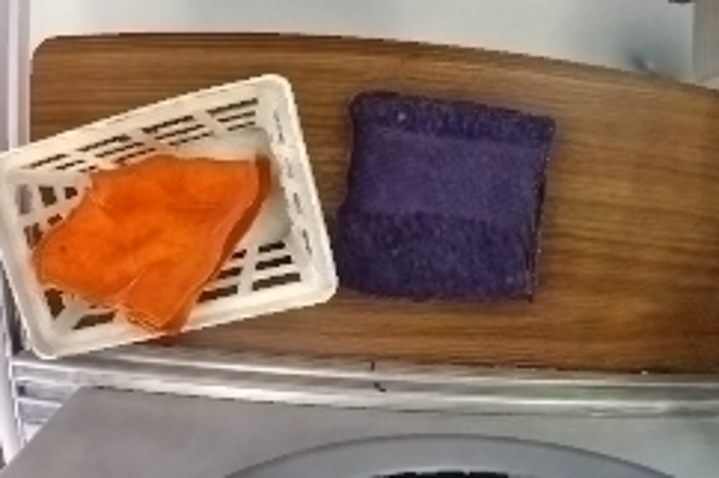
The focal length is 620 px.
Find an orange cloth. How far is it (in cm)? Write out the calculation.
Position in the image: (188, 209)
Edges: (89, 176), (222, 267)
Size in the image = √((222 - 89)² + (267 - 176)²) = 161 px
Actual size ≈ 7.6 cm
Depth = focal length · actual size / size in the image = 620 · 7.6 / 161 = 29.3 cm
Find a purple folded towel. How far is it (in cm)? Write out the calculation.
Position in the image: (444, 221)
Edges: (430, 302), (453, 101)
Size in the image = √((453 - 430)² + (302 - 101)²) = 202 px
Actual size ≈ 10.4 cm
Depth = focal length · actual size / size in the image = 620 · 10.4 / 202 = 31.9 cm
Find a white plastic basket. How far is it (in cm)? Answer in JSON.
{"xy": [10, 236], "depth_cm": 27.8}
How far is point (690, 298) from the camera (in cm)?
31.5
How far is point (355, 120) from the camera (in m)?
0.293
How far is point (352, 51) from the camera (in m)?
0.296
